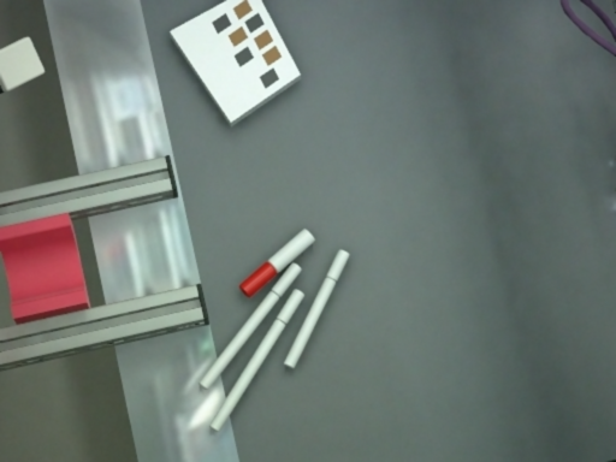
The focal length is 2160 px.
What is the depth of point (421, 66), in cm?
182.3
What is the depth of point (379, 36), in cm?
182.8
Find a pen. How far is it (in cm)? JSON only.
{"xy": [268, 344], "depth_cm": 175.8}
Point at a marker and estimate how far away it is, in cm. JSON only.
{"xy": [303, 238], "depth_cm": 177.4}
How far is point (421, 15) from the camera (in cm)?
183.3
